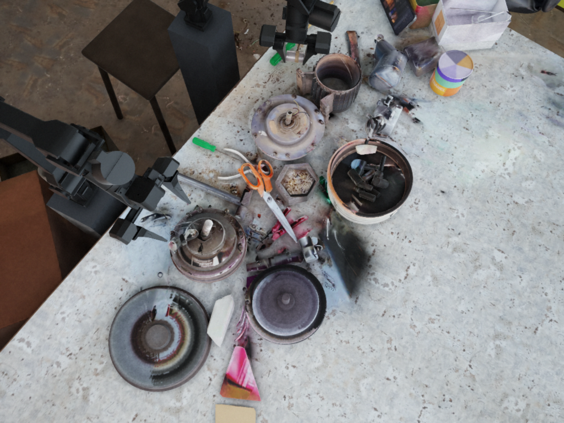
Operator: Tell me if the spot at (446,282) is nearer to the camera than 0.64 meters. Return a boolean.
Robot: False
Operator: How far is the small white block seen at (221,314) from where the picture was taken, in m?
Robot: Roughly 1.17 meters.
Operator: At what distance from the camera does the round bowl seen at (369,176) appear, in m?
Robot: Roughly 1.26 meters.
Operator: The orange handled scissors seen at (272,204) are how far from the camera, in m?
Robot: Roughly 1.27 meters.
Operator: Are the camera and the stool seen at (130,61) less than 0.9 meters apart? Return a boolean.
Robot: False
Operator: The stepped metal motor disc seen at (288,130) — depth, in m?
Robot: Roughly 1.29 meters.
Operator: How far is the fan end cover seen at (156,353) to the stool seen at (130,61), in m?
Robot: Roughly 1.15 meters.
